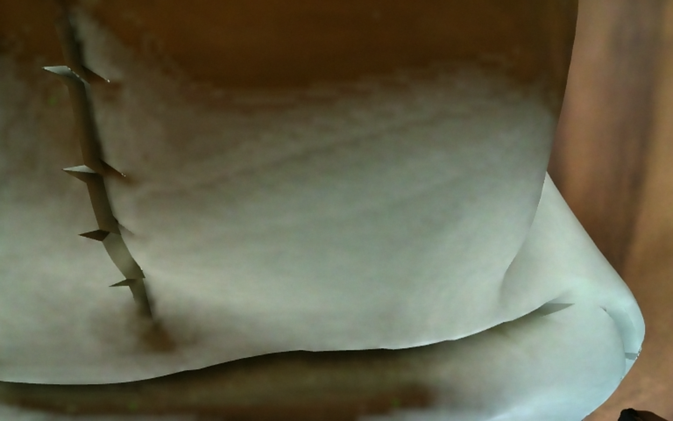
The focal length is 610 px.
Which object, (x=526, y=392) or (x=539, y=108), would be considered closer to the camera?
(x=539, y=108)

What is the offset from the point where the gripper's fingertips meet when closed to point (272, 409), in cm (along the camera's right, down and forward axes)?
(-0.3, -1.7, -3.9)

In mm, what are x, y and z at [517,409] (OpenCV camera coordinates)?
(20, 22, 67)

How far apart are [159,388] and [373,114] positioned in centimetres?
3.4

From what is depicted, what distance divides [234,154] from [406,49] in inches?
0.49

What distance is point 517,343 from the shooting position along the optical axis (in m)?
0.063

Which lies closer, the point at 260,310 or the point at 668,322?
the point at 260,310

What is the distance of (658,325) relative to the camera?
0.109 m

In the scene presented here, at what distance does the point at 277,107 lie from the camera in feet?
0.123

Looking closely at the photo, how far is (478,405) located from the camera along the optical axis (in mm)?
61

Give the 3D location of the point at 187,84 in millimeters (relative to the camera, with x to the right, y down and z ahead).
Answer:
(-9, -8, 37)

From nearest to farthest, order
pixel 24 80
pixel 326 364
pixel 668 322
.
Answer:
pixel 24 80, pixel 326 364, pixel 668 322

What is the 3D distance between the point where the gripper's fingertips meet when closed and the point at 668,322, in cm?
6.4

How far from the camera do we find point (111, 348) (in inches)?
2.00

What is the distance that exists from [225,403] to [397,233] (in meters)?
0.025

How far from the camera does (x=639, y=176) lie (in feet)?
0.260

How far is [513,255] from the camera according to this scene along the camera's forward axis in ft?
0.167

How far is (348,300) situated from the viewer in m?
0.049

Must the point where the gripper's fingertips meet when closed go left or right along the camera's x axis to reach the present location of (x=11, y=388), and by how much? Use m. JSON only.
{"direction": "left", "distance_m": 0.027}

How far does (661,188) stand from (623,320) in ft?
0.073

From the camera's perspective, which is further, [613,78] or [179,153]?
[613,78]

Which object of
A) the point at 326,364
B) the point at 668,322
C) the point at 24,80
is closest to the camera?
the point at 24,80

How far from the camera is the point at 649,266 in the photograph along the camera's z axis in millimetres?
95

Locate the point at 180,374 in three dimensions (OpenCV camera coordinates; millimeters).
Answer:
(-14, 15, 56)
